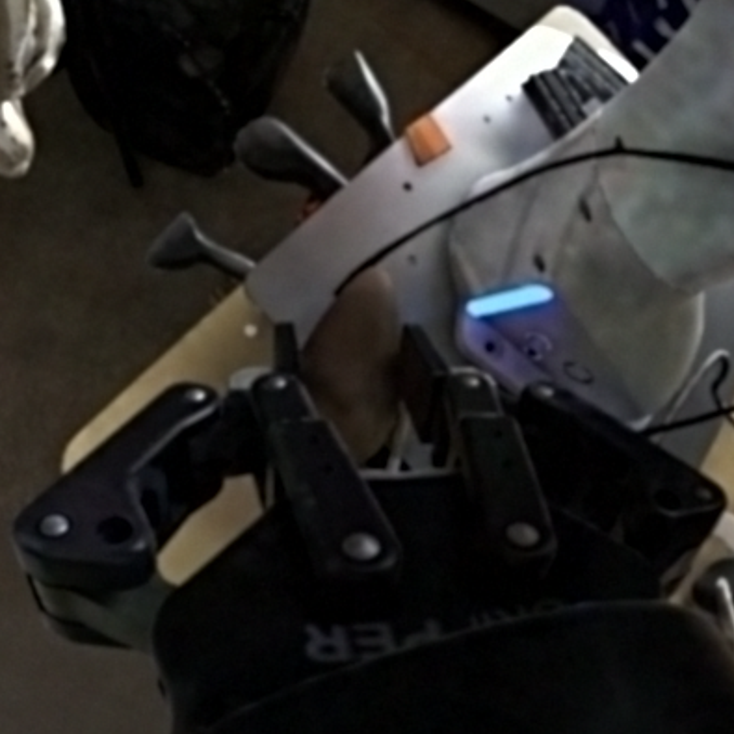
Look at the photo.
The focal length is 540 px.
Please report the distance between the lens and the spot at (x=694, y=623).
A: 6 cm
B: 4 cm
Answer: B
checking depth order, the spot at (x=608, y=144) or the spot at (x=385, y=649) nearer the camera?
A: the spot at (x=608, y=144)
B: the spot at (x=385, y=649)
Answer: B
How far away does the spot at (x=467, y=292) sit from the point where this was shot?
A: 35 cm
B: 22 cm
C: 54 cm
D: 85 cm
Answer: A
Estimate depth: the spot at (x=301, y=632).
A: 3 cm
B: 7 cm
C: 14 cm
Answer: B
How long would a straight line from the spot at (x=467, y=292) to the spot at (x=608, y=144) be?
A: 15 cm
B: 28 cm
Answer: A
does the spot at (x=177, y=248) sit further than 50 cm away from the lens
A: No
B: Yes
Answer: A
